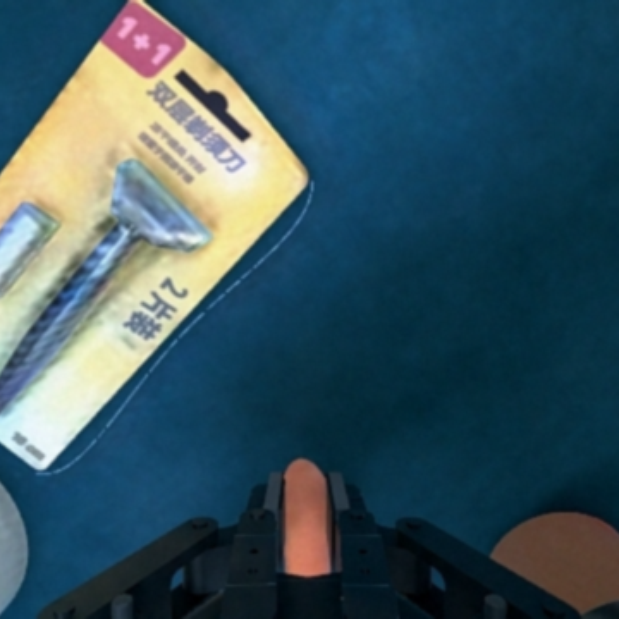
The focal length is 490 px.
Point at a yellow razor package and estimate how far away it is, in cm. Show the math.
Pixel: (28, 275)
Opposite edges: (3, 170), (189, 310)
Apparent size = √((189 - 3)² + (310 - 170)²) = 233 px
Real size ≈ 9.4 cm
Distance from the camera = focal length × real size / apparent size = 490 × 9.4 / 233 = 19.8 cm
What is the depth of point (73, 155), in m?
0.199
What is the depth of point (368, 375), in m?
0.226
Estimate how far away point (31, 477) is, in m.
0.237
